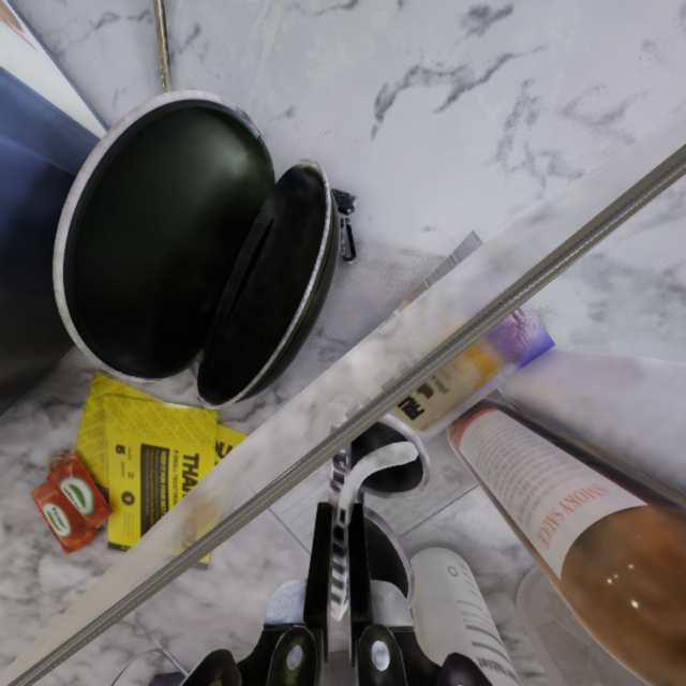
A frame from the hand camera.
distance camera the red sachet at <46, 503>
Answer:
0.189 meters, roughly.
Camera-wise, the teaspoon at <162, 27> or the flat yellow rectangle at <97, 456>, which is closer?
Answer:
The teaspoon is closer to the camera.
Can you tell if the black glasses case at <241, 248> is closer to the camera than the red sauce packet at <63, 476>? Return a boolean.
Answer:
true
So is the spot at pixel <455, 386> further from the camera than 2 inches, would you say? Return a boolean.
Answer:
true
